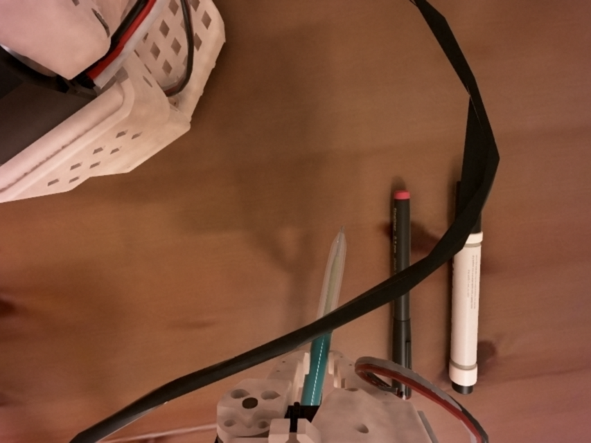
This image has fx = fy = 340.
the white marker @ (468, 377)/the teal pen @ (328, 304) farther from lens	The white marker
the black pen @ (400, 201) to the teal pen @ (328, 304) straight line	7.4 centimeters
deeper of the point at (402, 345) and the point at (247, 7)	The point at (402, 345)
